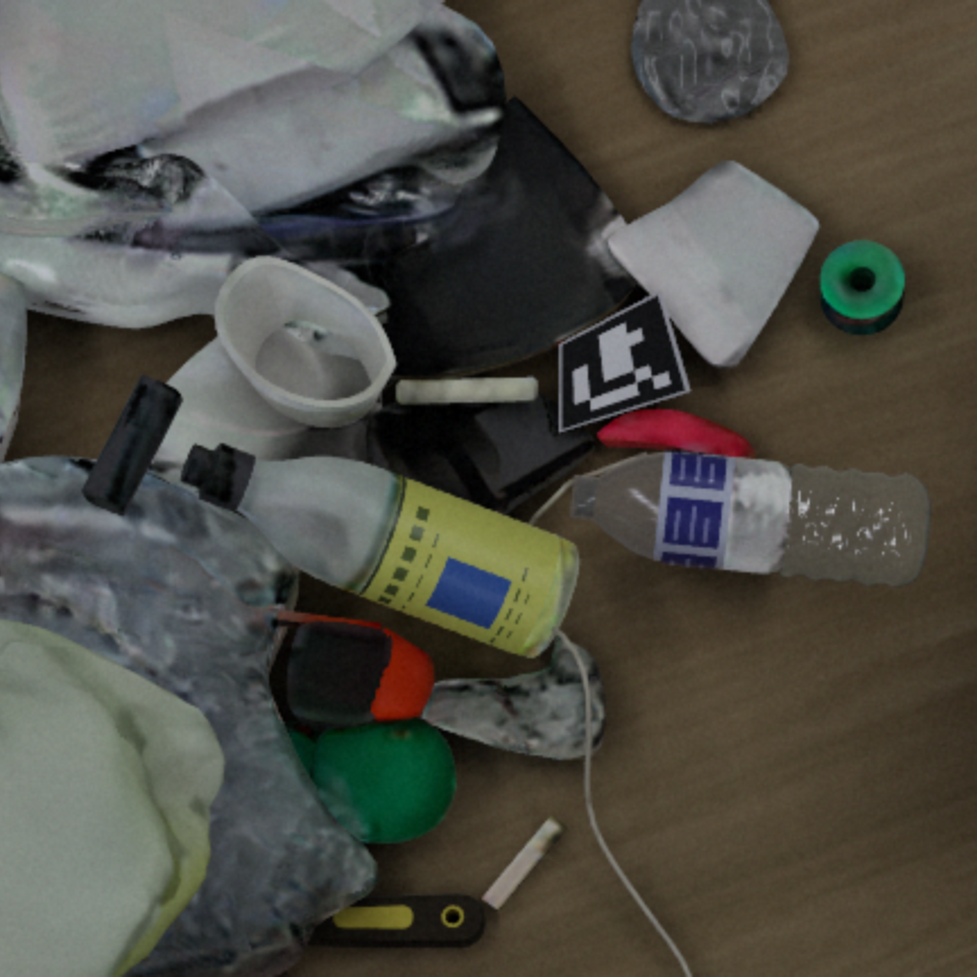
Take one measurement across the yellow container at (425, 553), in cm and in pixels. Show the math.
Physical size: about 20.5 cm
Endpoints: (185, 461), (567, 607)
Apparent size = sqrt((567 - 185)^2 + (607 - 461)^2) = 409 px
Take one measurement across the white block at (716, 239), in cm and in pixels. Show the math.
Physical size: about 7.9 cm
Endpoints: (678, 195), (775, 306)
Apparent size = sqrt((775 - 678)^2 + (306 - 195)^2) = 147 px
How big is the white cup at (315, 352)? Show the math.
Physical size: about 9.7 cm
Endpoints: (220, 289), (379, 395)
Apparent size = sqrt((379 - 220)^2 + (395 - 289)^2) = 191 px
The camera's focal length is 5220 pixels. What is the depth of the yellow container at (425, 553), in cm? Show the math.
Distance = focal length * physical size / apparent size = 5220 * 20.5 / 409 = 261.6 cm
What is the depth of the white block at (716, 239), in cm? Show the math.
Distance = focal length * physical size / apparent size = 5220 * 7.9 / 147 = 280.5 cm
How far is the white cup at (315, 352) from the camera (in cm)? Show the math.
Distance = focal length * physical size / apparent size = 5220 * 9.7 / 191 = 265.1 cm
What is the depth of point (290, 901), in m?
2.62
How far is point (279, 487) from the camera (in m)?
2.62
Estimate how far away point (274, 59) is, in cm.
274.3
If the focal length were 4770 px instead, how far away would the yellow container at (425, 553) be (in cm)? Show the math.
Distance = focal length * physical size / apparent size = 4770 * 20.5 / 409 = 239.1 cm
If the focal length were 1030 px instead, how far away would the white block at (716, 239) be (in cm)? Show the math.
Distance = focal length * physical size / apparent size = 1030 * 7.9 / 147 = 55.4 cm
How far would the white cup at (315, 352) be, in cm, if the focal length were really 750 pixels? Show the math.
Distance = focal length * physical size / apparent size = 750 * 9.7 / 191 = 38.1 cm
